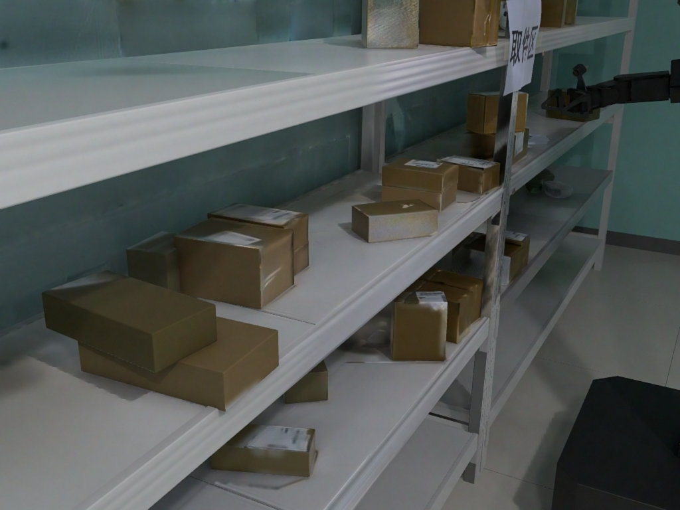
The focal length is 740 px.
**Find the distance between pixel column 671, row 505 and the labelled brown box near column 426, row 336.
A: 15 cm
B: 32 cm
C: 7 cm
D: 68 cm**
D

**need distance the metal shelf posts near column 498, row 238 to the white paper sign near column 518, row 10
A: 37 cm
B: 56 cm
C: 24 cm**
B

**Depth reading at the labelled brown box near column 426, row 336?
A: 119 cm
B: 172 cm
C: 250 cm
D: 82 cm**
B

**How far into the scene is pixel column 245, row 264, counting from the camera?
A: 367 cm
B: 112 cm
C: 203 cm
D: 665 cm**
B

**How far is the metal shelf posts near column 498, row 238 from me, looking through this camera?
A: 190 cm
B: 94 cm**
A

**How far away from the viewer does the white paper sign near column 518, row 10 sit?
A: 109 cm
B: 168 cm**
B

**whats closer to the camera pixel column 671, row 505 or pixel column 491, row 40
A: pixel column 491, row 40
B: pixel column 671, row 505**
A

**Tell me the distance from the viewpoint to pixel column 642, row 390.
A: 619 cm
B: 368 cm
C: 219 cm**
C

